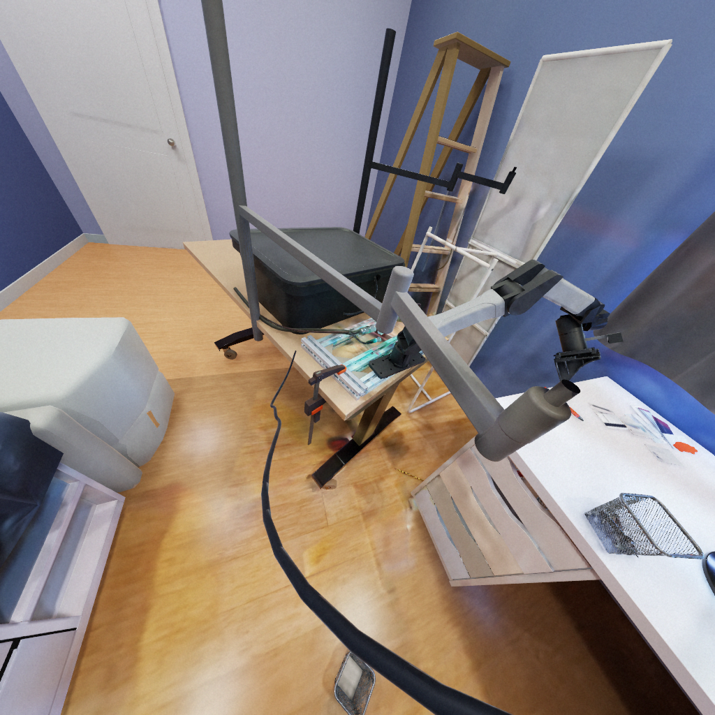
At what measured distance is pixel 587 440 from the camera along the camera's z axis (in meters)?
0.686

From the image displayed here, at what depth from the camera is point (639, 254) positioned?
2.834 feet

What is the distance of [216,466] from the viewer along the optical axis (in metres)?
1.088

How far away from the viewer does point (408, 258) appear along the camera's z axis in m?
1.520

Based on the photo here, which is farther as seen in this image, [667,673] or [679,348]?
[667,673]

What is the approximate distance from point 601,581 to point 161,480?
2082mm

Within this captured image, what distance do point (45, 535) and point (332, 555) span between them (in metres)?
0.896

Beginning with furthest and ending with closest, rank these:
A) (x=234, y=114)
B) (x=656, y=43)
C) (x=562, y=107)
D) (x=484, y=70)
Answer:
(x=484, y=70) > (x=562, y=107) > (x=656, y=43) > (x=234, y=114)

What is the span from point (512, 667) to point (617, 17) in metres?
2.471

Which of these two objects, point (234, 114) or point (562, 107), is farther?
point (562, 107)

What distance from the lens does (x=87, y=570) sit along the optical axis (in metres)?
0.757

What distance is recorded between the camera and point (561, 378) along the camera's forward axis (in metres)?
0.715

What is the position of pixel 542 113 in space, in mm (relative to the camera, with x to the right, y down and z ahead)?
(709, -933, 857)

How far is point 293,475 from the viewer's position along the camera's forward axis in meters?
1.125

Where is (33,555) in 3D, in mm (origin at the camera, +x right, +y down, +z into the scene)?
(-870, 531, 601)

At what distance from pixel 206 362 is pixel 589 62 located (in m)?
2.172

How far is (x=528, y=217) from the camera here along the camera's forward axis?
3.241 feet
